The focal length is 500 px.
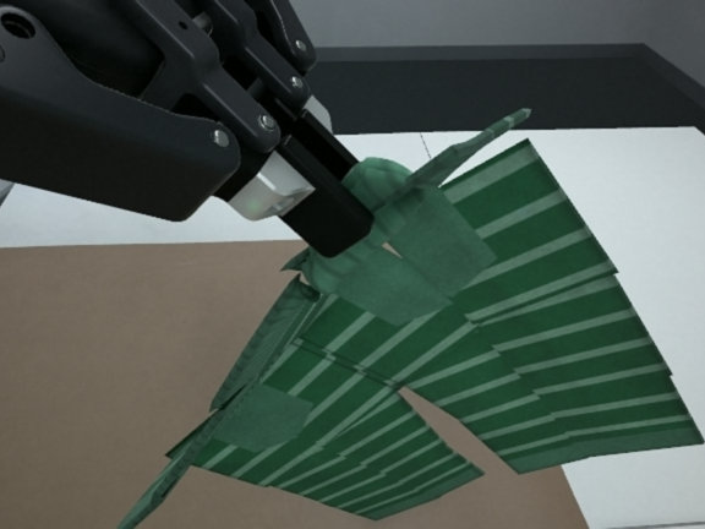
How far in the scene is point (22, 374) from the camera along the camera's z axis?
60.8cm

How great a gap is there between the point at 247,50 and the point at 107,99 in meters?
0.056

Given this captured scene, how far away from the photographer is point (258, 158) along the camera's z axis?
0.132 metres

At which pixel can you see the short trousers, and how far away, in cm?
(528, 333), 29.2 cm

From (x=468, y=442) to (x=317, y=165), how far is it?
0.526 metres

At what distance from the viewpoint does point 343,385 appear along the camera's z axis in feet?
1.065

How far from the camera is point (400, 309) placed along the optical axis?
0.281 m

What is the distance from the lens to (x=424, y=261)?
10.12 inches

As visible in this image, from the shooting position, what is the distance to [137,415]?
58.2cm

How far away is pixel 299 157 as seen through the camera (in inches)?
5.49

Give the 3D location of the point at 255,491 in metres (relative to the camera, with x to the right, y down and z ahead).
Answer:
(-0.104, 0.243, 0.532)

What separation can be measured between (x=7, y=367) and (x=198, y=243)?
31.9 cm

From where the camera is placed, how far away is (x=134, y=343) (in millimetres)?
655

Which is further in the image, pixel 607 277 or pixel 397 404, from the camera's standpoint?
pixel 397 404

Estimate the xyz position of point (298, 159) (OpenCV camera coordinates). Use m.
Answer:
(-0.015, -0.029, 0.139)

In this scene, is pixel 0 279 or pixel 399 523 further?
pixel 0 279

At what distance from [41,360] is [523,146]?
0.653m

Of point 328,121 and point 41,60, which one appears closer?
point 41,60
